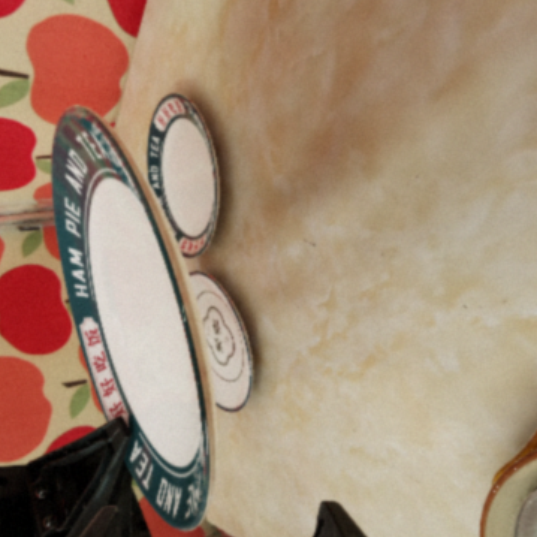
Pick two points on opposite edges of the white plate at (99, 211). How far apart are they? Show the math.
Real size ~ 15.2 cm
Opposite edges: (79, 104), (194, 527)
Size in the image = sqrt((194 - 79)**2 + (527 - 104)**2) = 438 px
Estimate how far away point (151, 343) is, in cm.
17.2
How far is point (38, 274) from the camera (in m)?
0.784
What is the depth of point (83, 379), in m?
0.759
